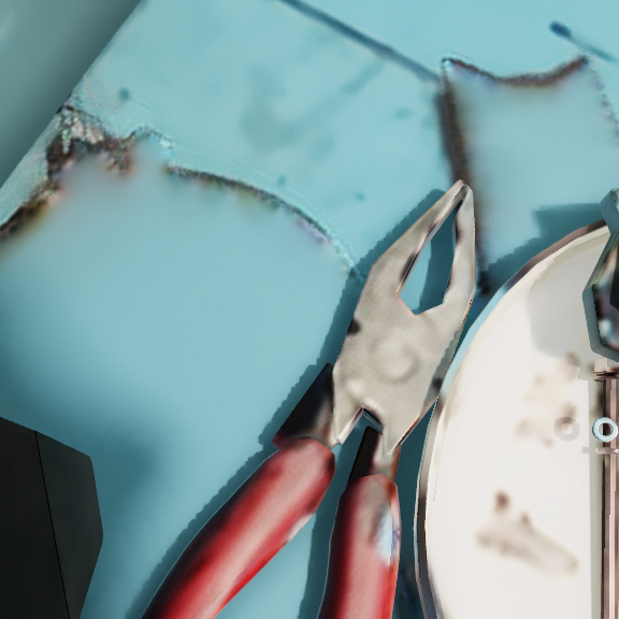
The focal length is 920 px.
The gripper must shift which way to line up with the red handled pliers @ 396,391, left or right?
(A) right (B) left
(A) right
Please report the left/right offset of the long bolt @ 606,372 from the gripper.
(A) left 7 cm (B) right 7 cm
(B) right 7 cm
How far does the hand have to reach forward to get level with the long bolt @ 606,372?
(A) 18 cm (B) 12 cm (C) 6 cm (D) 8 cm
(B) 12 cm
Along the direction of approach, how far does the red handled pliers @ 396,391 lie ahead of the tips?
(A) 8 cm (B) 5 cm (C) 12 cm (D) 3 cm
(C) 12 cm
